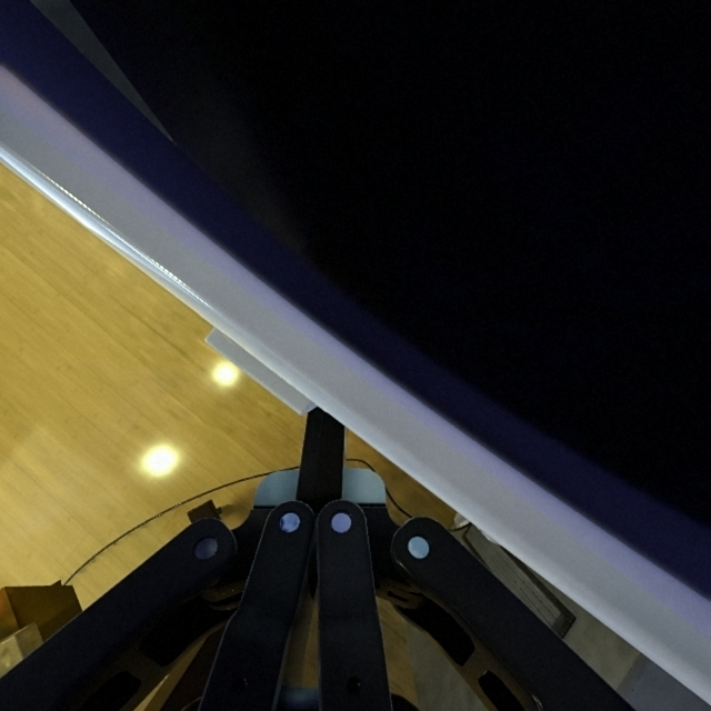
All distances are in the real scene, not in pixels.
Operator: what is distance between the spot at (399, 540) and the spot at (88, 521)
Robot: 1.568 meters.
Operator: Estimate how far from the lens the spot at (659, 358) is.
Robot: 0.212 meters.
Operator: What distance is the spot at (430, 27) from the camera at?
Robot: 0.132 meters.
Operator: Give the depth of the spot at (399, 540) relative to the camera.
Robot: 0.082 meters.
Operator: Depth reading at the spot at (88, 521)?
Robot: 1.236 meters.
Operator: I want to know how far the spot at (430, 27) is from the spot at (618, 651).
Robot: 0.725 meters.
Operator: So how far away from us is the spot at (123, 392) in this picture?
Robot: 1.288 meters.
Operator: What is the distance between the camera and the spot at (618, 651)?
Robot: 0.499 meters.
